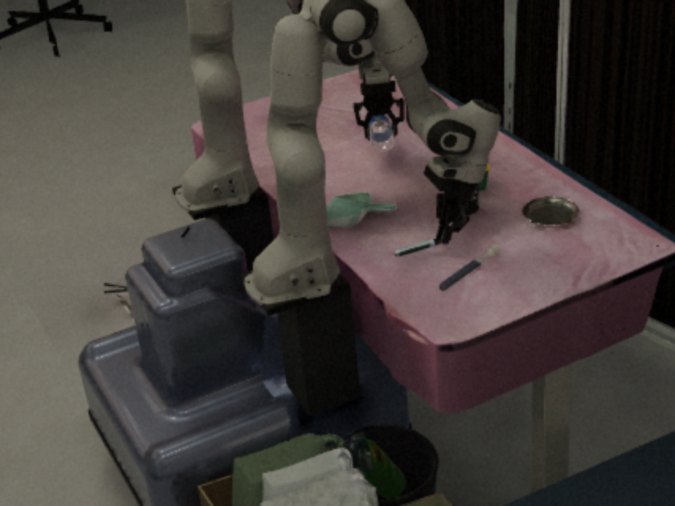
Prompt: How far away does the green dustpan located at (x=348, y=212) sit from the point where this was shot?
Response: 3.03 m

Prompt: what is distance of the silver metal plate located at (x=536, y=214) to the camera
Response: 2.95 m

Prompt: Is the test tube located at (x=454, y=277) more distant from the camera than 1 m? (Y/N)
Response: Y

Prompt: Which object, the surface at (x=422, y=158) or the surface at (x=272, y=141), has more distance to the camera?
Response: The surface at (x=422, y=158)

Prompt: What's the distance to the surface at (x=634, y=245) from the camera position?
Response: 2.79 m

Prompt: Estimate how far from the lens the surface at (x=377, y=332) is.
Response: 2.78 m

